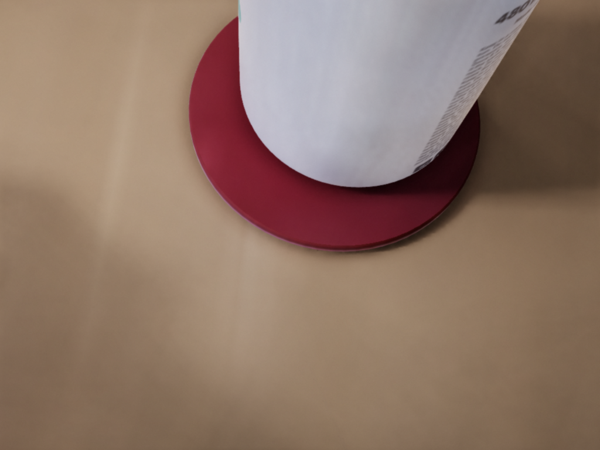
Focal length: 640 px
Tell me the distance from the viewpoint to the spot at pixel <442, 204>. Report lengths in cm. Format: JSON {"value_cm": 19.2}
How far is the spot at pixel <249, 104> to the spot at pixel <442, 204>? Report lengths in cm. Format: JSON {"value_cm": 6.4}
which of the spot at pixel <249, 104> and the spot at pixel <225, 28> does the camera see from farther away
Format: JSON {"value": "spot at pixel <225, 28>"}
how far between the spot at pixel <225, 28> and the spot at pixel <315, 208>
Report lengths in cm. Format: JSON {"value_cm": 6.7}
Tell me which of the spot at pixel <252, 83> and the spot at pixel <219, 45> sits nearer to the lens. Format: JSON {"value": "spot at pixel <252, 83>"}
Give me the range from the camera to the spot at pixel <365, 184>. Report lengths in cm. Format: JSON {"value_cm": 18.3}
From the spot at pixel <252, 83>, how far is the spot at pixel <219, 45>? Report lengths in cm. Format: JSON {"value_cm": 4.6}
